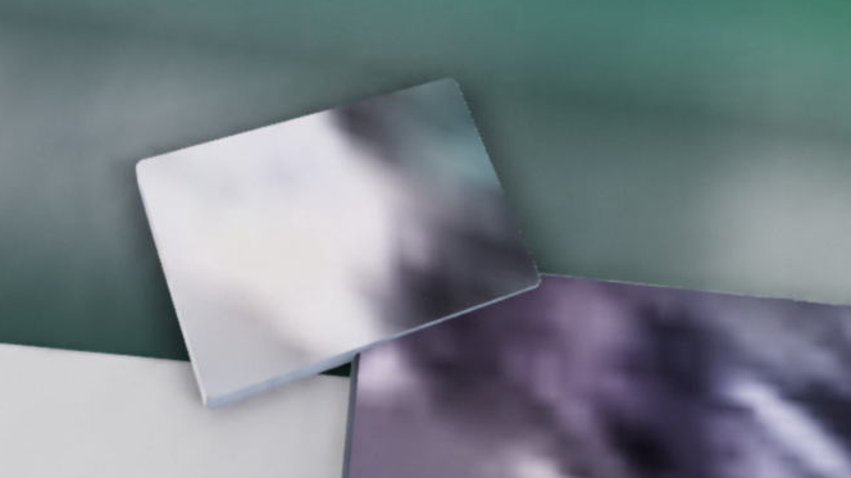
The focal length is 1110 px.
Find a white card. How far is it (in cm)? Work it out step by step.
Position in the image: (260, 209)
Opposite edges: (169, 287), (501, 185)
Apparent size = √((501 − 169)² + (287 − 185)²) = 347 px
Real size ≈ 11.8 cm
Distance from the camera = focal length × real size ÷ apparent size = 1110 × 11.8 ÷ 347 = 37.7 cm
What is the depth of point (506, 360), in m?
0.372
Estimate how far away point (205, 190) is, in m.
0.371
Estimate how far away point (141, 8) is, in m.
0.415
